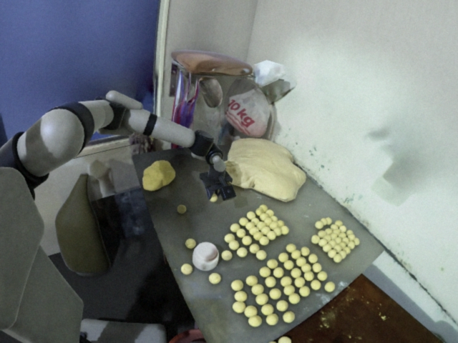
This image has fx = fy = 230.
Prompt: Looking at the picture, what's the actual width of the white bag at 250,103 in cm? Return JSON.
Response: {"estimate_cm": 26.7}

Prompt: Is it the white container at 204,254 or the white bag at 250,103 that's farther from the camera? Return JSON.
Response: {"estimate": "white bag"}

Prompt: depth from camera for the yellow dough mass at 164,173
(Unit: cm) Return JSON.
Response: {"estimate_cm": 91.1}

